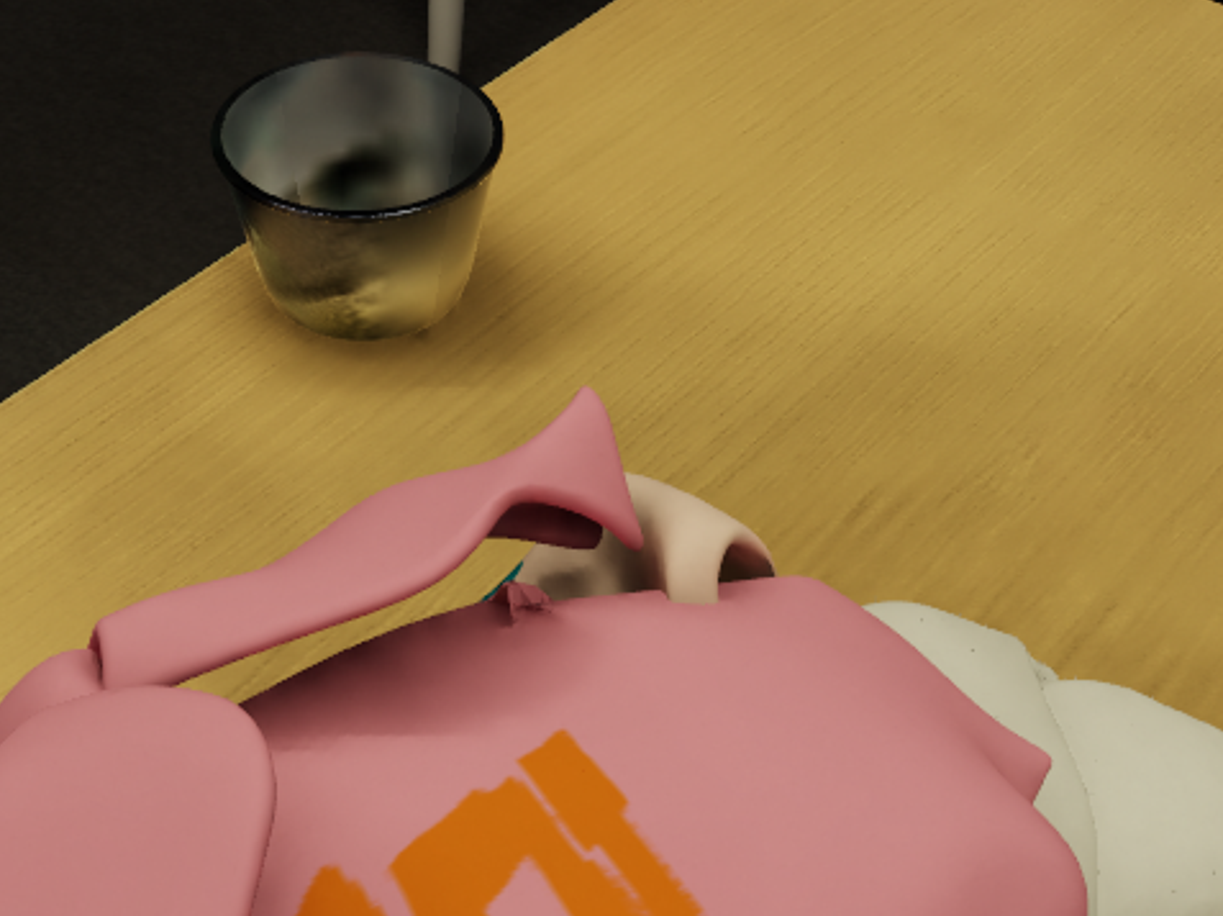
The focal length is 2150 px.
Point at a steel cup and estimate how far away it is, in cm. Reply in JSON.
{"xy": [365, 162], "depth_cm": 63.5}
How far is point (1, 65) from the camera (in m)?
2.008
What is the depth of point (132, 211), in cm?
186.0
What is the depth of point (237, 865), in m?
0.279
